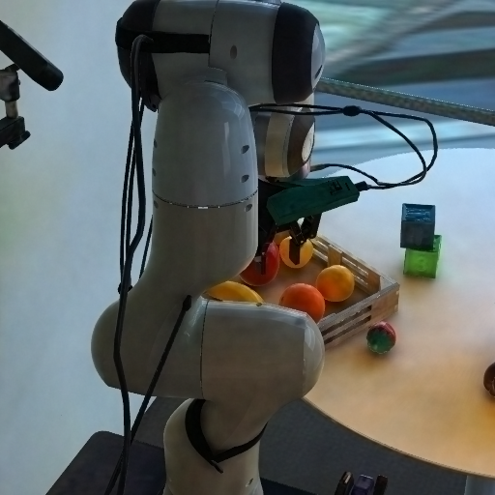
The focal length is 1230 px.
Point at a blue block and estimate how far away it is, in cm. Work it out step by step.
Position in the image: (421, 216)
Edge pixels: (416, 248), (419, 204)
Apparent size = √((419 - 416)² + (248 - 204)²) = 44 px
Real size ≈ 7.5 cm
Depth = focal length · real size / apparent size = 1230 · 7.5 / 44 = 209.7 cm
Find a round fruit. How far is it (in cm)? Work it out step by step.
Position in the image: (332, 284)
Edge pixels: (322, 270), (348, 296)
Apparent size = √((348 - 322)² + (296 - 270)²) = 37 px
Real size ≈ 5.9 cm
Depth = focal length · real size / apparent size = 1230 · 5.9 / 37 = 196.1 cm
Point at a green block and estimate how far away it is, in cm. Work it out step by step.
Position in the image: (422, 258)
Edge pixels: (405, 252), (439, 257)
Apparent size = √((439 - 405)² + (257 - 252)²) = 34 px
Real size ≈ 5.7 cm
Depth = focal length · real size / apparent size = 1230 · 5.7 / 34 = 206.2 cm
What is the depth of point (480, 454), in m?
1.72
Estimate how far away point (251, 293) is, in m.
1.95
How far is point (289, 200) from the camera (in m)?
1.74
